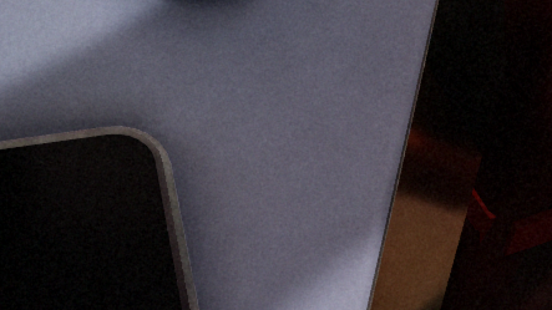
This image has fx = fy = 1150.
**Question:** Find the depth of the surface at 102,303. [centimetres] Digits only.
**Answer:** 26.2

**Question:** closest to cam between the surface at 532,238 and the surface at 104,275?
**Answer:** surface at 104,275

**Question:** Need depth of the surface at 482,304 from the camera. [centimetres] Digits only.
**Answer:** 99.5

**Question:** Is the surface at 506,214 in excess of 200cm from the lens?
**Answer:** No

